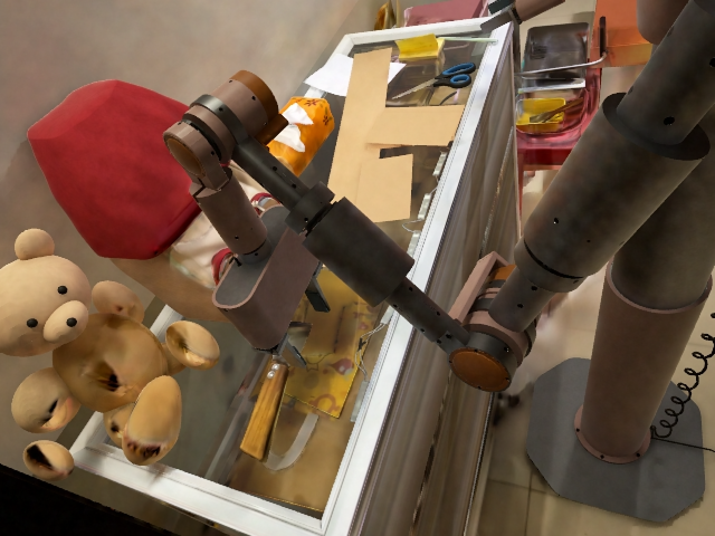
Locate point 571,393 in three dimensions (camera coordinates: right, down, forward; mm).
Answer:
(716, 421, 1612)

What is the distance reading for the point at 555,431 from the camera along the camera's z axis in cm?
155.0

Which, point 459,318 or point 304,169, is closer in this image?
point 459,318

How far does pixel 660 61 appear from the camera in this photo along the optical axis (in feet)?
0.846

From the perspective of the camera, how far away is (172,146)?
40.9cm

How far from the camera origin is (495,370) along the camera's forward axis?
17.08 inches

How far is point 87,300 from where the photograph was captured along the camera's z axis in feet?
2.109

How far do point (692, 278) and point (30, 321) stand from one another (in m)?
0.987

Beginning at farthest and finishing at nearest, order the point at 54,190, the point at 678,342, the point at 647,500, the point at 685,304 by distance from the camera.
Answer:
the point at 647,500
the point at 678,342
the point at 685,304
the point at 54,190

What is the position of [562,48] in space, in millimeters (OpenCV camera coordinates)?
(809, -866, 1899)

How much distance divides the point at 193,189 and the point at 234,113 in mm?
82

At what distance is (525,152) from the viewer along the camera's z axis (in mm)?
1613

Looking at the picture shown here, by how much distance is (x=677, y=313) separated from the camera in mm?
874

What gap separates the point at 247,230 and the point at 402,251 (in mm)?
153

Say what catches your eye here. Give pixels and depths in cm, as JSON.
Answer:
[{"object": "white paper sheet", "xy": [321, 79], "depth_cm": 126.7}, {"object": "paint scraper", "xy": [255, 447], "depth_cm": 65.2}, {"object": "flat tan rectangular sheet", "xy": [382, 191], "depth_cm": 93.5}, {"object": "long flat tan strip", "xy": [351, 146], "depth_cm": 106.7}, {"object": "plush teddy", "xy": [103, 380], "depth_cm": 65.4}]

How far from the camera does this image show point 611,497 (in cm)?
139.6

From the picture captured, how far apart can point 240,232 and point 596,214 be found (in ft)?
1.013

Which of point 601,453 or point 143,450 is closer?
point 143,450
